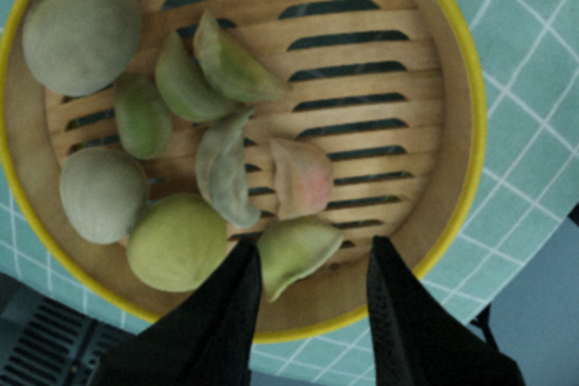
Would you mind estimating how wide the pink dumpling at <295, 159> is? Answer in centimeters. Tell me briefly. Something like 2.8 centimeters.
